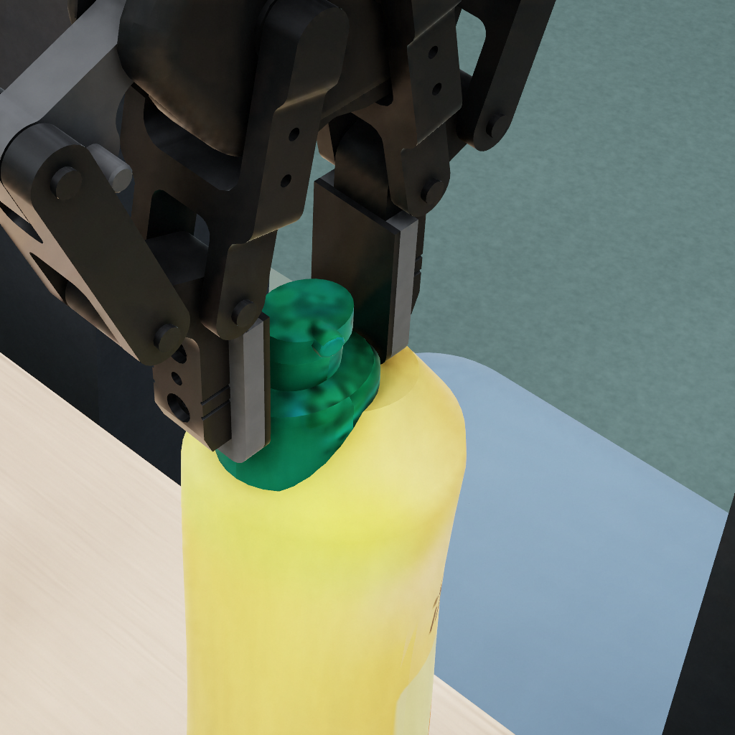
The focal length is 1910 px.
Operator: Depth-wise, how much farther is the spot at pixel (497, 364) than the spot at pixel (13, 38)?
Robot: 1026 mm
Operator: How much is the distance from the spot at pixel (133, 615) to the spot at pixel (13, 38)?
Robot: 308 mm
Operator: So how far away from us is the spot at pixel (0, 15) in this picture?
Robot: 912 mm
